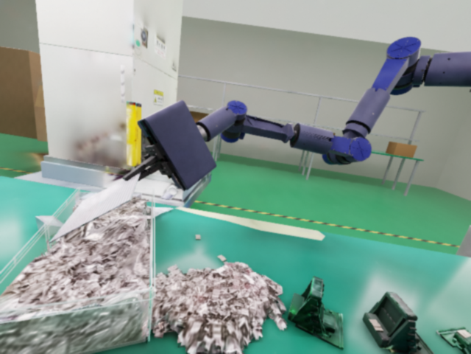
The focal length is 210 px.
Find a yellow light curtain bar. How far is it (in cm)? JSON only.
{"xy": [131, 159], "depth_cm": 64.3}
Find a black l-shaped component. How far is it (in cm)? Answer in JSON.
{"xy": [388, 317], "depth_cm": 29.5}
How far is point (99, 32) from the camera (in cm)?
59.0
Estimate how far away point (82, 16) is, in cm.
58.4
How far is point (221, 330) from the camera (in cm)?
25.8
